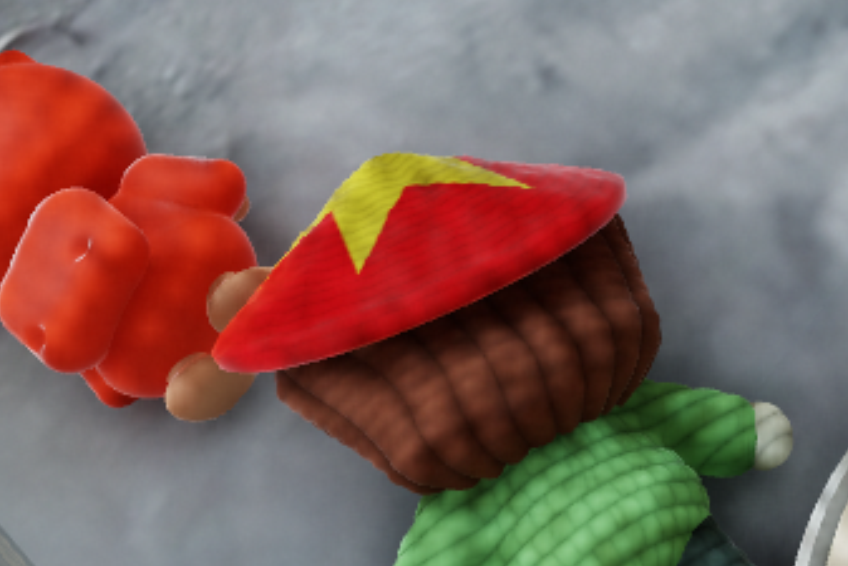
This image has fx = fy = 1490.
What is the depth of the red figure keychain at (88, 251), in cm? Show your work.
Real size ≈ 4.5 cm
Endpoints: (30, 352), (148, 151)
Size in pixels = √((148 − 30)² + (352 − 151)²) = 233 px
Depth = focal length × real size ÷ size in pixels = 1490 × 4.5 ÷ 233 = 28.8 cm
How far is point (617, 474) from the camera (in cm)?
23.2
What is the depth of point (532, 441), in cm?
23.3
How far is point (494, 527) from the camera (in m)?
0.232
